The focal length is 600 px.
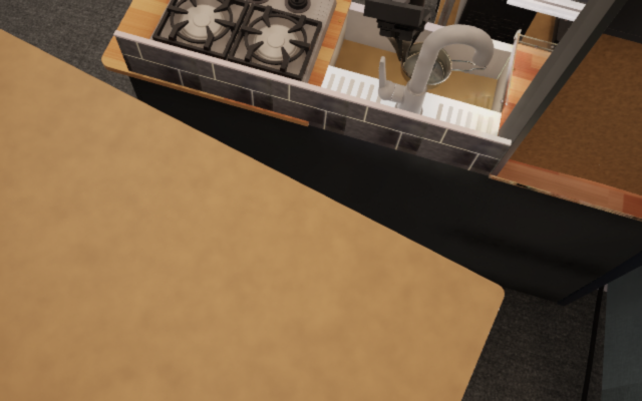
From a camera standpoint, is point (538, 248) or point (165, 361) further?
point (538, 248)

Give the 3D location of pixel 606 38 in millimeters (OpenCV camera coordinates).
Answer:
(344, -195, 718)

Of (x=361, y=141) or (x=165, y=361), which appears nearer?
(x=165, y=361)

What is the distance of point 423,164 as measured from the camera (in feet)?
3.431

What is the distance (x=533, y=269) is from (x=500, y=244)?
0.129 metres

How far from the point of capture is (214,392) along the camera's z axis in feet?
2.121

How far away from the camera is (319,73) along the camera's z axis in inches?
41.53

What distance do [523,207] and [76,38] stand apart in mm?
1309

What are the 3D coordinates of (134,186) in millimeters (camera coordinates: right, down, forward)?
(-231, -17, 738)

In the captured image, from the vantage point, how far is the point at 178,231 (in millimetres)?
719

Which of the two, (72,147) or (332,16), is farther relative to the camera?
(332,16)

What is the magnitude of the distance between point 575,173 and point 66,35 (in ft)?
4.614

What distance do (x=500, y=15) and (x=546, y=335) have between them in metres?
0.764

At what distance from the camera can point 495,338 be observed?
4.636ft

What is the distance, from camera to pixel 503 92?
109.1 centimetres

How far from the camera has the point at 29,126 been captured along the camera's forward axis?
2.504ft

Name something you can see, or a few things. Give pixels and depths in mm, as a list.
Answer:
- tap lever [388, 90]: 983 mm
- tap spout [474, 37]: 832 mm

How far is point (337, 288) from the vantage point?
0.702 meters
